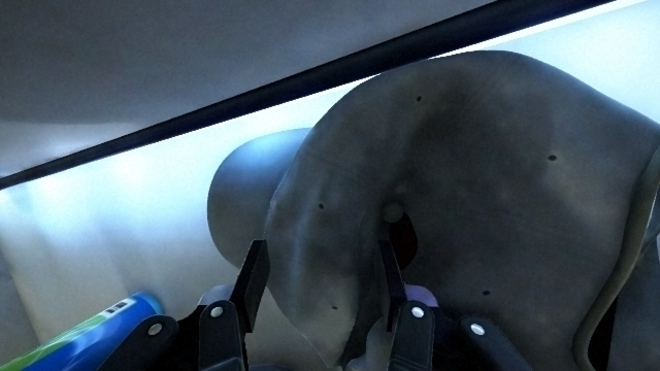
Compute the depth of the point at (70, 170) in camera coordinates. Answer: 34.0 cm
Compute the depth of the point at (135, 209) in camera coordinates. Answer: 30.1 cm
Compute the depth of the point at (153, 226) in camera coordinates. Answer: 29.5 cm
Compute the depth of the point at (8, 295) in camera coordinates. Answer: 51.6 cm
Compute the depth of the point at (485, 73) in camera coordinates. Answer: 9.5 cm
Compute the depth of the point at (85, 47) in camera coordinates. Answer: 7.1 cm
